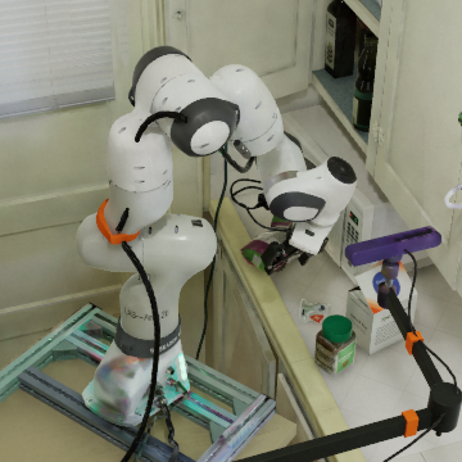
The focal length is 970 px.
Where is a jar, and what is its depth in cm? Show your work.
Pixel: (342, 359)
Edge pixels: (314, 352), (355, 352)
Size in the image = 355 − 314 = 41 px
Physical size ≈ 9.0 cm
Depth = focal length × physical size ÷ size in the image = 970 × 9.0 ÷ 41 = 212.9 cm
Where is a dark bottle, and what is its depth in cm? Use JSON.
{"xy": [340, 23], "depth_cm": 241.1}
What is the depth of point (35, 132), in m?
2.511
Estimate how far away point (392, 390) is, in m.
2.129
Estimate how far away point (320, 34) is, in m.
2.480
